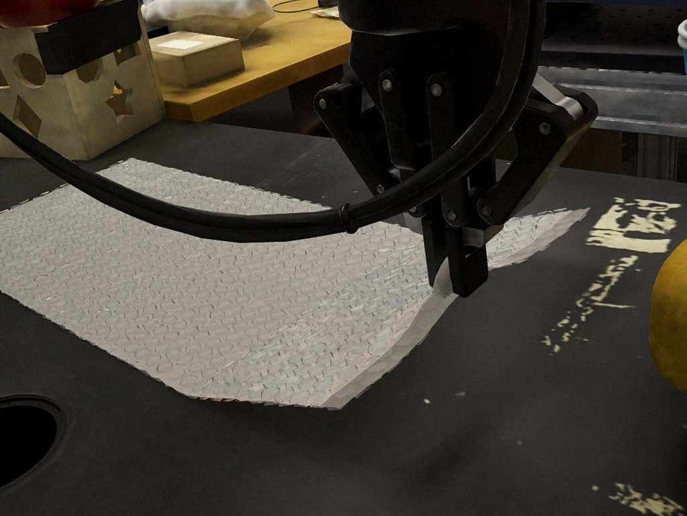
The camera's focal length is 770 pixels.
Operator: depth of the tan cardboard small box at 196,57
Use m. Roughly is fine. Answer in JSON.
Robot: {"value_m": 0.93}
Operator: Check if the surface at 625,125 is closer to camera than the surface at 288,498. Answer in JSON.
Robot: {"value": false}
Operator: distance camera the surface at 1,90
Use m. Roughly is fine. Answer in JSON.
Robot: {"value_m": 0.81}
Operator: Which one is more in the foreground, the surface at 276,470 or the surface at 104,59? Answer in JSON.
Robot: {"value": "surface at 276,470"}
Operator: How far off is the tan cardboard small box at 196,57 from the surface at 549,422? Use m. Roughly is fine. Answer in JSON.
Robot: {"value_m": 0.71}
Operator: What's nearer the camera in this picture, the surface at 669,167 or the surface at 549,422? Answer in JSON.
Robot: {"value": "surface at 549,422"}
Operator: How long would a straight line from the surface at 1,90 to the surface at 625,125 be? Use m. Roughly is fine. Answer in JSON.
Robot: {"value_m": 0.62}
